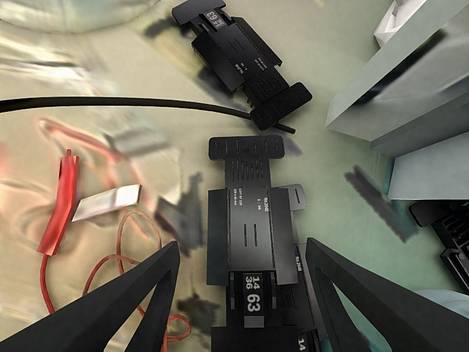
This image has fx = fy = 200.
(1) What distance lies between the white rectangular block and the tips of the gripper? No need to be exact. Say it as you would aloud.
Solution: eight centimetres
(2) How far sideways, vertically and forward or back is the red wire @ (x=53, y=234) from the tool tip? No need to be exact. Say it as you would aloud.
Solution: eleven centimetres left, zero centimetres up, one centimetre forward
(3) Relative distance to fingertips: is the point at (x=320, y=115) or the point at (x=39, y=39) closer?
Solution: the point at (x=320, y=115)
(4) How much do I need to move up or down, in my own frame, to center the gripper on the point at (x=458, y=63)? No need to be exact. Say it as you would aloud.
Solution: nine centimetres up
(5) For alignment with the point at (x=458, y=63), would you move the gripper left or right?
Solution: right
